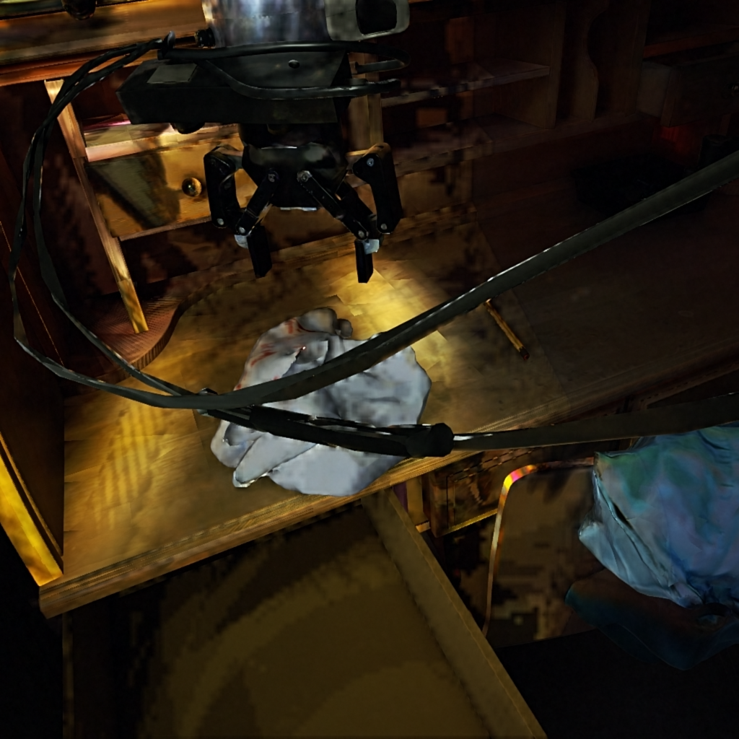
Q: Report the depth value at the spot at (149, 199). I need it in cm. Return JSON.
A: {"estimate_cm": 69.5}
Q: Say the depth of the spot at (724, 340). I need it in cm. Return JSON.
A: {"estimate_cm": 70.0}
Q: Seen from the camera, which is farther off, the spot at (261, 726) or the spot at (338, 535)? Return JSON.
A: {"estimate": "spot at (338, 535)"}
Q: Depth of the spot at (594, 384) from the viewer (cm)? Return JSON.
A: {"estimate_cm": 65.6}
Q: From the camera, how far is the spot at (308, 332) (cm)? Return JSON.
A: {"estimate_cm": 64.3}
